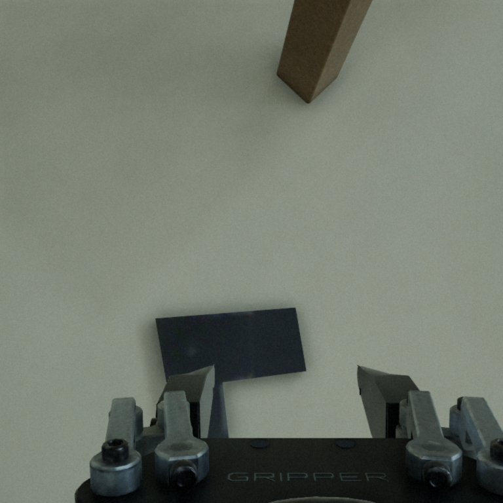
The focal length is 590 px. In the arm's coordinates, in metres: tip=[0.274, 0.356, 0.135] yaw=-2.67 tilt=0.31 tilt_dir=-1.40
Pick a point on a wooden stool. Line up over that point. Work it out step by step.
Wooden stool: pixel (335, 23)
Spot straight below the gripper: (250, 370)
Gap right in the image ≈ 0.045 m
Gap up in the image ≈ 0.204 m
Image right, in the arm's axes = (cos(yaw), sin(yaw)) = (cos(-2.67), sin(-2.67)) = (-0.891, -0.454)
Image up, in the arm's axes = (-sin(yaw), cos(yaw)) = (0.454, -0.891)
Move = gap right × image right + gap up × image up = 0.045 × (-0.891, -0.454) + 0.204 × (0.454, -0.891) = (0.053, -0.202) m
Goal = tip + move = (0.274, 0.356) + (0.053, -0.202) = (0.327, 0.154) m
Length of the move = √(0.053² + (-0.202)²) = 0.209 m
Already lined up (within 0.02 m)? 0.209 ≥ 0.02, so no
